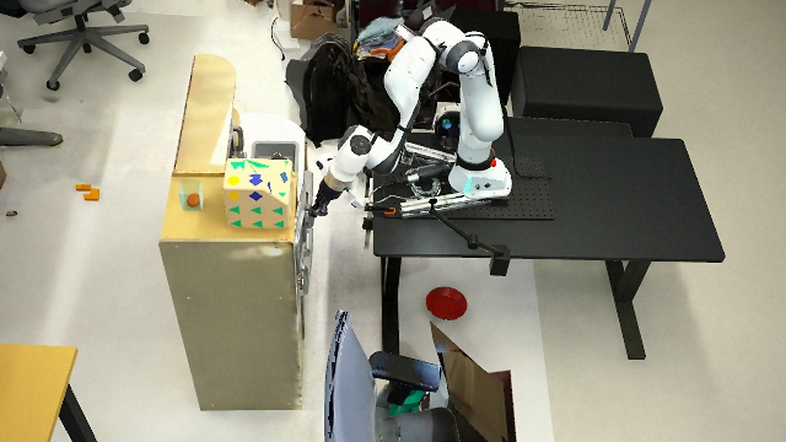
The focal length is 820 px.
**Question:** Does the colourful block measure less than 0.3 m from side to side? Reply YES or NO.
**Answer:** YES

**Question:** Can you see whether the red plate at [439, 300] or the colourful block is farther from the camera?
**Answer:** the red plate

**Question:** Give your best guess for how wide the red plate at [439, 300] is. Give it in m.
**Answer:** about 0.17 m

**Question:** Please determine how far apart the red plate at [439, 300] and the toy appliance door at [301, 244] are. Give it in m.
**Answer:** about 1.03 m

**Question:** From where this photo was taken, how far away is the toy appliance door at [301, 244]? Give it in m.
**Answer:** about 2.61 m

